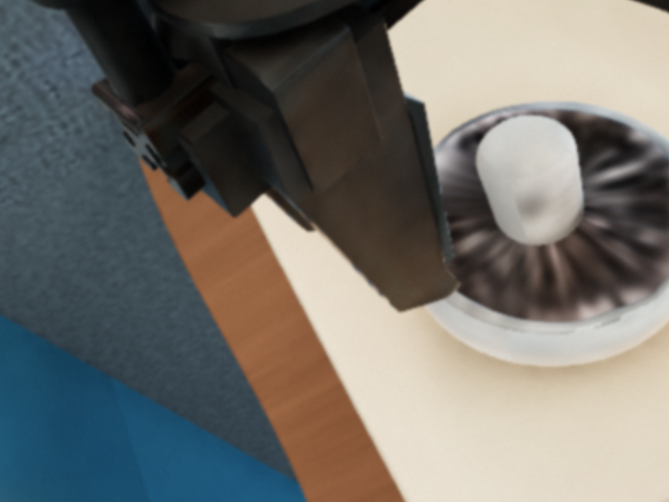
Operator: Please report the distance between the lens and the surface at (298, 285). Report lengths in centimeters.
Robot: ~15.9 centimeters.
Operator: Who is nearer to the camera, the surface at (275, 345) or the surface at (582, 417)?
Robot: The surface at (582, 417).
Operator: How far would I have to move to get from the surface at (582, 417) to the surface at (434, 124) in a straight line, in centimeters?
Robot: ~6.8 centimeters.
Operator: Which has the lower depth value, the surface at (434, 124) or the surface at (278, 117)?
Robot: The surface at (278, 117).
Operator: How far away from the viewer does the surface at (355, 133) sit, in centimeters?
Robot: ~7.5 centimeters.
